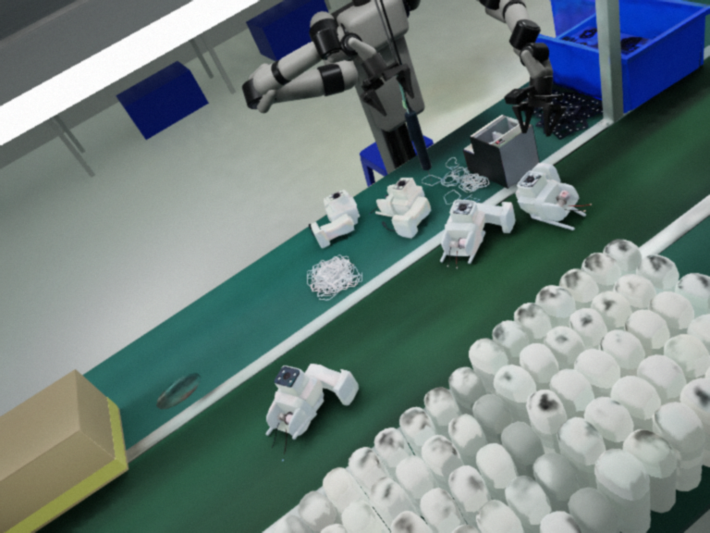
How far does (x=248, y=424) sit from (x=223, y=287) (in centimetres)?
56.4

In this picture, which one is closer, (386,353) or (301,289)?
(386,353)

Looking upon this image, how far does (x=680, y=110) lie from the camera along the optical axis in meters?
1.679

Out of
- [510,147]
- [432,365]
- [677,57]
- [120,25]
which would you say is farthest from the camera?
[677,57]

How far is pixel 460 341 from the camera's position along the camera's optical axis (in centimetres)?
135.4

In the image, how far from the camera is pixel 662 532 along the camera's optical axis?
0.935 metres

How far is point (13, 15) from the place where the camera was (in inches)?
14.01

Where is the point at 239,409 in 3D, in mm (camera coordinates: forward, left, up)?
(1442, 290, -360)

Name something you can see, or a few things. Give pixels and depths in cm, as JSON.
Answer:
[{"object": "white gaskets", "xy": [330, 278], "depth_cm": 167.0}]

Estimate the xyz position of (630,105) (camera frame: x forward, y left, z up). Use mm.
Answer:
(1742, -837, 491)

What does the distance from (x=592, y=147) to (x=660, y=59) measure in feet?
1.081

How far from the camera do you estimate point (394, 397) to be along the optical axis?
4.288 feet

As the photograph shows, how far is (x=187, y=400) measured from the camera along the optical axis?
1.528 meters

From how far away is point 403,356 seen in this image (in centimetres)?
138.2

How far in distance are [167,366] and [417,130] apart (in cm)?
99.8

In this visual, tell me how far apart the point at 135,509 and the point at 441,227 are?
3.540 ft

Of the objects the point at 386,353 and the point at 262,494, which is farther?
the point at 386,353

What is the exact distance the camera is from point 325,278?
1670 millimetres
